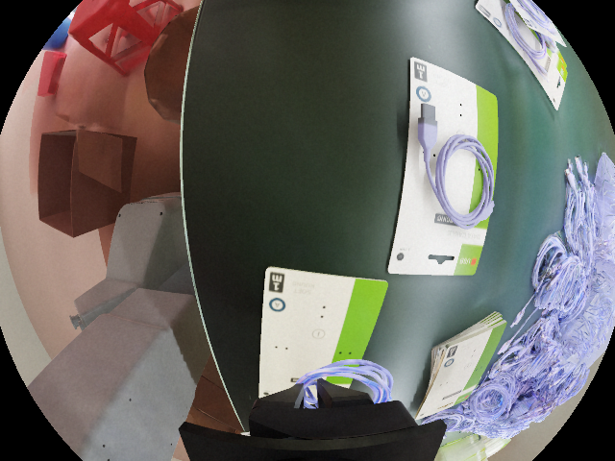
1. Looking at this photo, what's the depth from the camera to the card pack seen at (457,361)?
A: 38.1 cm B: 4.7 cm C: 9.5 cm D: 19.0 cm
D: 19.0 cm
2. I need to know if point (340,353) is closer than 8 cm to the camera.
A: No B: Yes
A: No
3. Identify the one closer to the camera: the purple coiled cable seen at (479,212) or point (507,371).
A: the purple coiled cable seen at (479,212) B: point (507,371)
A: the purple coiled cable seen at (479,212)
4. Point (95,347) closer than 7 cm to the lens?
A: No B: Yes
A: No
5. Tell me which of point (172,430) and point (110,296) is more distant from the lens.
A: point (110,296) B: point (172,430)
A: point (110,296)
